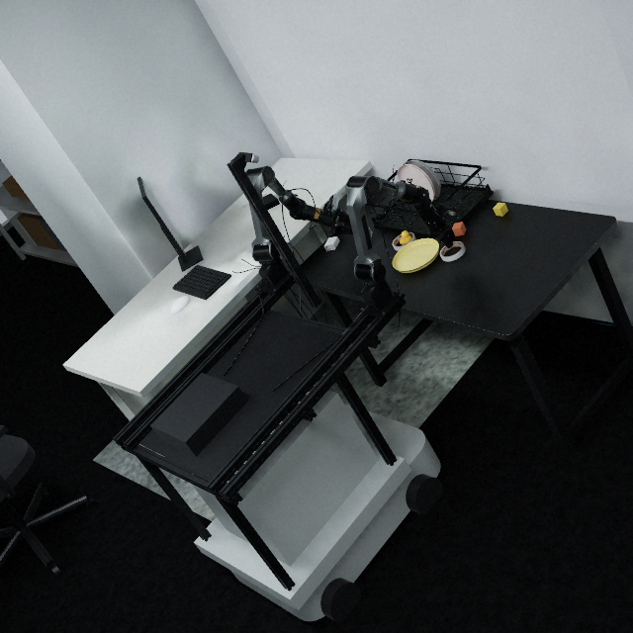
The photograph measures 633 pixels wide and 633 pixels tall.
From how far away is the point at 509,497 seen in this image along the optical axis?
12.162ft

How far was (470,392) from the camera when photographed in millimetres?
4234

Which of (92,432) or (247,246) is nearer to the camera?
(247,246)

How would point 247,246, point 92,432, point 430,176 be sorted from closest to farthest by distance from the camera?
1. point 430,176
2. point 247,246
3. point 92,432

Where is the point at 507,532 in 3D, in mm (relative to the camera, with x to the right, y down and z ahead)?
(641, 724, 3592)

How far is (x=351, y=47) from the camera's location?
4055 mm

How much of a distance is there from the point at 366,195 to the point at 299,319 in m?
0.607

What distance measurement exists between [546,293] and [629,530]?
2.587 feet

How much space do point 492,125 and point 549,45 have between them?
49.4cm

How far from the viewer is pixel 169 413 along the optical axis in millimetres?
3594

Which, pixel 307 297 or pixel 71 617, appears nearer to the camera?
pixel 307 297

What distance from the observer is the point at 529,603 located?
10.926 feet

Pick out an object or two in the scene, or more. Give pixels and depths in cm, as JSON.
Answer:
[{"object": "keyboard", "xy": [208, 282], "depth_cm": 428.4}, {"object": "screen", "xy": [168, 231], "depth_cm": 436.1}, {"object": "yellow plate", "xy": [411, 257], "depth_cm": 393.2}]

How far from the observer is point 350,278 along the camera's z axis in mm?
4028

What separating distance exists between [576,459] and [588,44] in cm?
139.5

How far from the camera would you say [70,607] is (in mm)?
4355

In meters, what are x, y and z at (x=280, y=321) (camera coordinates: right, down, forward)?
(-0.130, 0.020, 3.858)

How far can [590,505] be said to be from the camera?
351.5 cm
